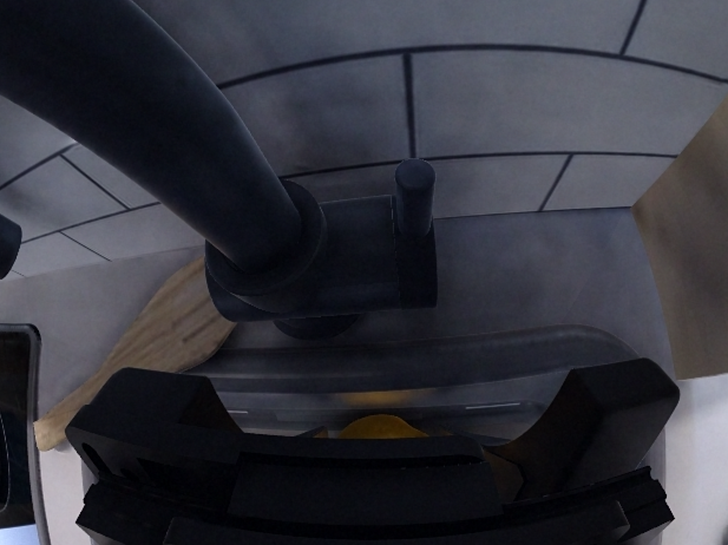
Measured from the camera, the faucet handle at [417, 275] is 8.3 cm away.
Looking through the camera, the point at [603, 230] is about 11.4 cm away.
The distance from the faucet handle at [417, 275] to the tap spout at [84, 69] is 7.6 cm.
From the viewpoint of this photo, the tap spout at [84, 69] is 2.6 cm away.
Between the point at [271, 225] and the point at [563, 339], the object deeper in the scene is the point at [563, 339].
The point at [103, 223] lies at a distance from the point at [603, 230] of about 19.5 cm.
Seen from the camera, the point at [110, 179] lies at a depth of 8.7 cm.
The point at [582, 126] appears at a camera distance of 7.6 cm.
